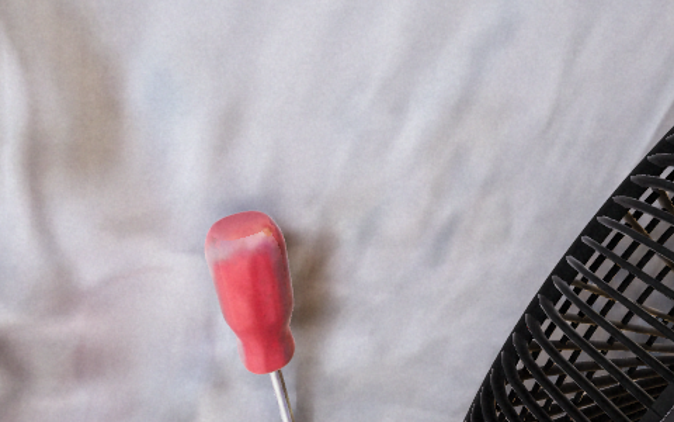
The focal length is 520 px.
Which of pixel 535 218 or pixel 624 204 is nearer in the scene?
pixel 624 204

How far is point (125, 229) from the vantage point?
5.75 inches

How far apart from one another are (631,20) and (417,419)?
171mm

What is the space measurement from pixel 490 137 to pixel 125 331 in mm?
134

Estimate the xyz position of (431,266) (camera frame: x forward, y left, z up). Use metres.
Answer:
(0.192, -0.034, -0.020)

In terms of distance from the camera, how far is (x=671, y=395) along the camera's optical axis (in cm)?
10.2

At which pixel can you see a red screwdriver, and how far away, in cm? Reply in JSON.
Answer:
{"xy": [263, 324], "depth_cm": 14.8}

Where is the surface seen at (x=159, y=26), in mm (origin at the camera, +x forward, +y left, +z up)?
(130, 45, 47)

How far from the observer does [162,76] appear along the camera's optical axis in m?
0.135

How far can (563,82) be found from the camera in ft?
0.598

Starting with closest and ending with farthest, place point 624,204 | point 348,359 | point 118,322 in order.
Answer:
1. point 624,204
2. point 118,322
3. point 348,359

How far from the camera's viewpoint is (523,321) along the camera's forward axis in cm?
14.8

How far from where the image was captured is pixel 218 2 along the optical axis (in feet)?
0.437

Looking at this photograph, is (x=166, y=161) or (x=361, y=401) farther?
(x=361, y=401)

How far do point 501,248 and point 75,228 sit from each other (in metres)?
0.148

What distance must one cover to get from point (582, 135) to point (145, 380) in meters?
0.175

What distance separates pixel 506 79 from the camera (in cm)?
17.3

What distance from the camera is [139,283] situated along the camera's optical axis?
154 millimetres
